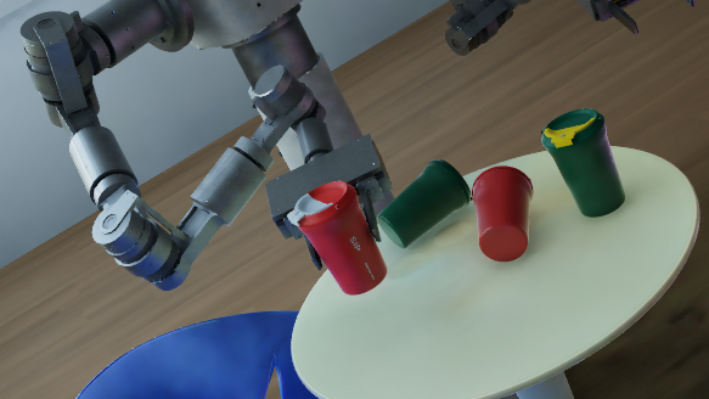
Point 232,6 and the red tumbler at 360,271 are 0.68 m apart.
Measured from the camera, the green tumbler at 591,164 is 1.45 m away.
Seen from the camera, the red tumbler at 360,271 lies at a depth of 1.40 m.
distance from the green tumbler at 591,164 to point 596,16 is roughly 0.47 m
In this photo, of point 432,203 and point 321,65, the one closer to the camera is point 432,203.
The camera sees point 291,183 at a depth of 1.52 m.
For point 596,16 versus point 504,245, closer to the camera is point 504,245.
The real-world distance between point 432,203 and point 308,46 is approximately 0.52 m.
